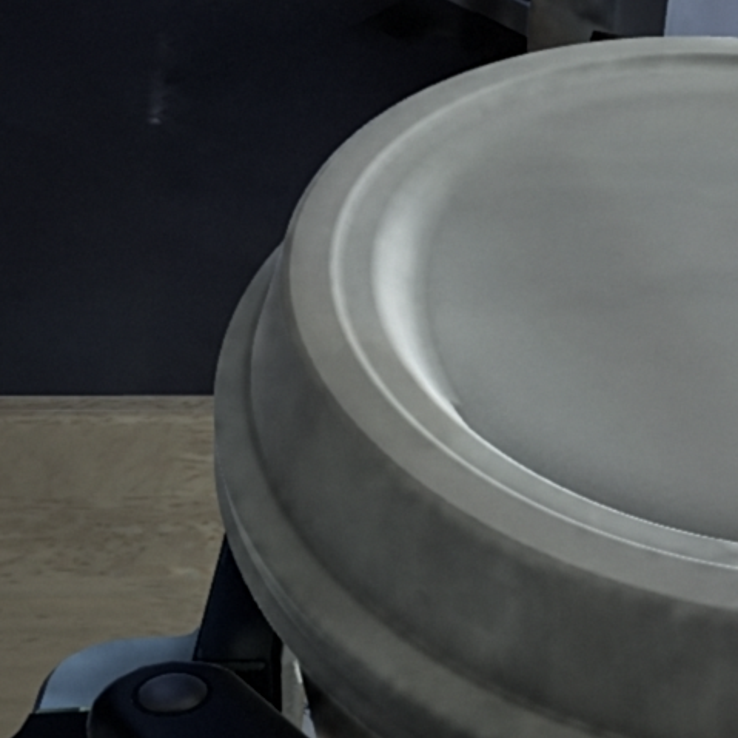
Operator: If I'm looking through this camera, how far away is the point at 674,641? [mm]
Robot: 98 mm
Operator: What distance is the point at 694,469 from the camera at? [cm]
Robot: 12 cm
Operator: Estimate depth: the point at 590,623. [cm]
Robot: 10 cm
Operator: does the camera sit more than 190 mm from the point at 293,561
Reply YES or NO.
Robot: NO
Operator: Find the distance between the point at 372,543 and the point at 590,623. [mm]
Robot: 18 mm
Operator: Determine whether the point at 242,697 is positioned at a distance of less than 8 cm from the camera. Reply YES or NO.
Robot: NO
